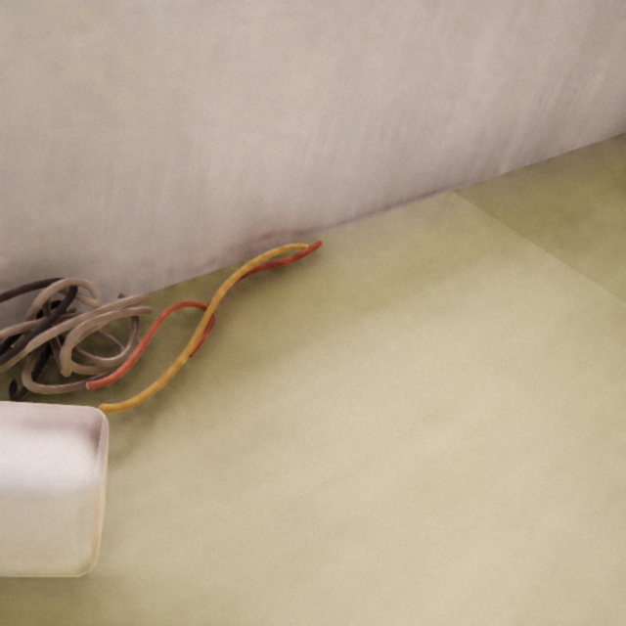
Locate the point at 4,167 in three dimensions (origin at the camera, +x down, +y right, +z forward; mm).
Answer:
(-42, -89, 205)

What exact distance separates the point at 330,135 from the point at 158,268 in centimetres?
9.1

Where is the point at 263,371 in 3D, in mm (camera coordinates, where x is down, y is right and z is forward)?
(21, -18, 258)

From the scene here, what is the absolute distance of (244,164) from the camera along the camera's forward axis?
273 mm

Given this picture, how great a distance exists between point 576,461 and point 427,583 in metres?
0.084

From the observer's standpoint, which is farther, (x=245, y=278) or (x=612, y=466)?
(x=245, y=278)

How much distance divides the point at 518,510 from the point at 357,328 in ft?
0.310

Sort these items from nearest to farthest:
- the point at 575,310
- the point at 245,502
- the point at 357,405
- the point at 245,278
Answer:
the point at 245,502 < the point at 357,405 < the point at 245,278 < the point at 575,310

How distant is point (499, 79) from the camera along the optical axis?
1.202 ft

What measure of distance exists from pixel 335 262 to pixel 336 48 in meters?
0.093

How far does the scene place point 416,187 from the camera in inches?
14.65

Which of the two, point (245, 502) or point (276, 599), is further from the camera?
point (245, 502)

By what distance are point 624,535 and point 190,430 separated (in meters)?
0.146

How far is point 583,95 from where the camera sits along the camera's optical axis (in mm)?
448

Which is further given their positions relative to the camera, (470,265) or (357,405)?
(470,265)

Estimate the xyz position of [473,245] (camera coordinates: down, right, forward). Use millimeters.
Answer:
(-34, 81, 360)

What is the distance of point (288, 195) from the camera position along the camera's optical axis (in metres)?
0.302

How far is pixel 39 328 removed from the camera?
215 millimetres

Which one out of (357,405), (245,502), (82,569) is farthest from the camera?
(357,405)

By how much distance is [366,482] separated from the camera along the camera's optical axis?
8.98 inches

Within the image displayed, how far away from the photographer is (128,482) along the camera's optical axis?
210 mm

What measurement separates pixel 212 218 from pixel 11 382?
0.097 metres

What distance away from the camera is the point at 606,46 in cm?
43.0
